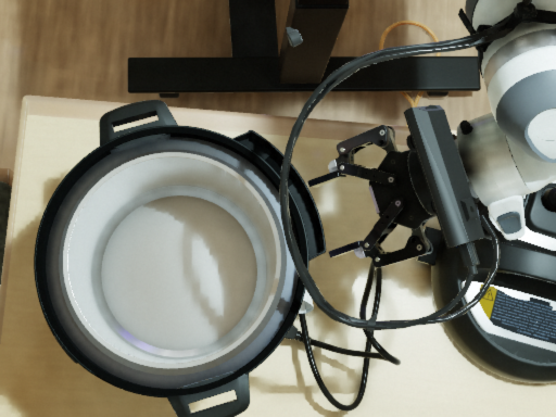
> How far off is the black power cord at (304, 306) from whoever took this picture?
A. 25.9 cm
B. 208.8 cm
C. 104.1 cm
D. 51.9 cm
C
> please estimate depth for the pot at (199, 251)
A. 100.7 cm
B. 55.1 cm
A
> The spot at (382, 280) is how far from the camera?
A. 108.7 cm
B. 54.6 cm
A
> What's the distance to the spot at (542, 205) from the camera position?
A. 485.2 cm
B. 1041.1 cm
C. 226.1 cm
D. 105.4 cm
D
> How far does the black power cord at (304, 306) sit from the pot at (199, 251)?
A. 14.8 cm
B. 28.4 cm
A
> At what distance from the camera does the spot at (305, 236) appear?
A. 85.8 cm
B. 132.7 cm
A
